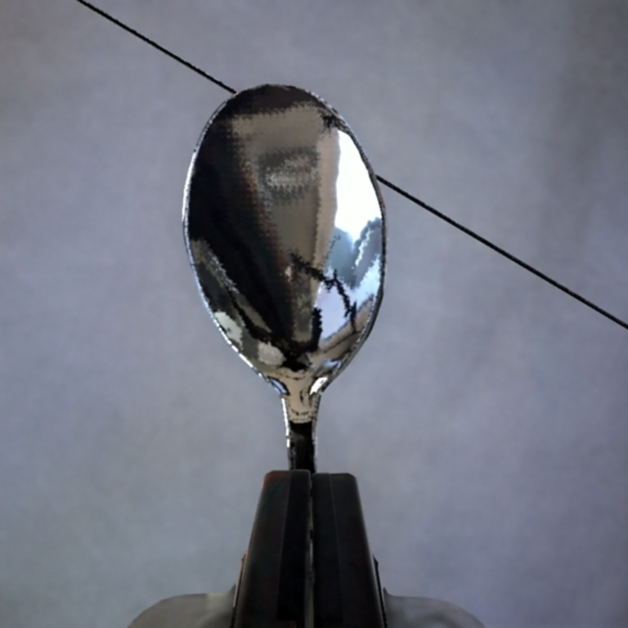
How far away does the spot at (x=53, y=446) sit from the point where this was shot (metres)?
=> Approx. 0.179 metres
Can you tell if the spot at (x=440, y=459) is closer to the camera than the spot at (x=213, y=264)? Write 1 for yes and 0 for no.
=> 0
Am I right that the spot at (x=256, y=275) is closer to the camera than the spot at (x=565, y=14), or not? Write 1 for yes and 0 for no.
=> 1
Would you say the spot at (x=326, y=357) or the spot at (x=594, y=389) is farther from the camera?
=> The spot at (x=594, y=389)
